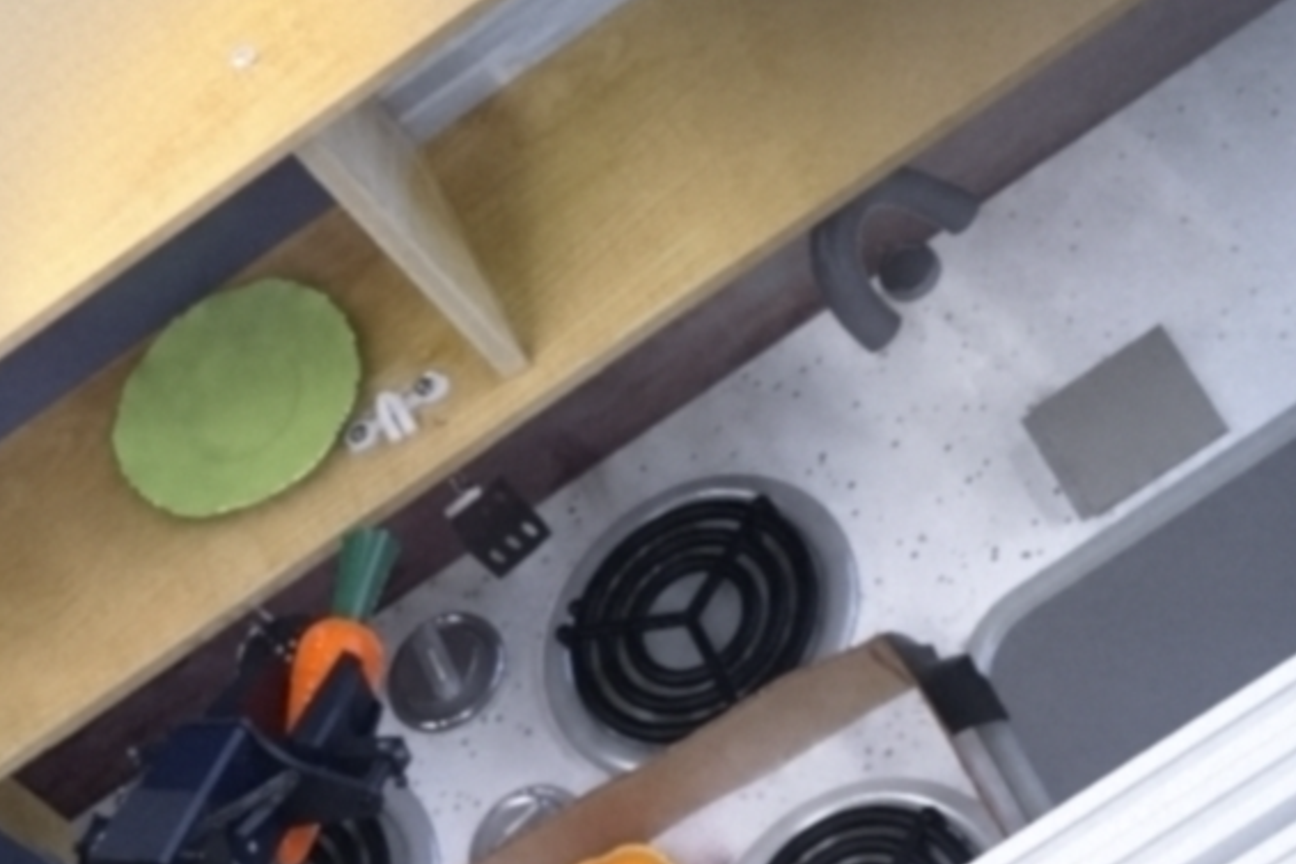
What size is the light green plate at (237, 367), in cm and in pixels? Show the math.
Physical size ≈ 9.9 cm
Edge pixels: (128, 481), (345, 318)
Apparent size = sqrt((345 - 128)^2 + (481 - 318)^2) = 271 px
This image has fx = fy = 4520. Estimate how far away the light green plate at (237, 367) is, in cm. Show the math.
Distance = focal length * physical size / apparent size = 4520 * 9.9 / 271 = 165.1 cm
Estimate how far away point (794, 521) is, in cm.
179.9
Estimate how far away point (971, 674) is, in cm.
171.5
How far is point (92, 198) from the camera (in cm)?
147.6
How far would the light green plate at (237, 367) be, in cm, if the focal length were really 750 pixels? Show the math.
Distance = focal length * physical size / apparent size = 750 * 9.9 / 271 = 27.4 cm
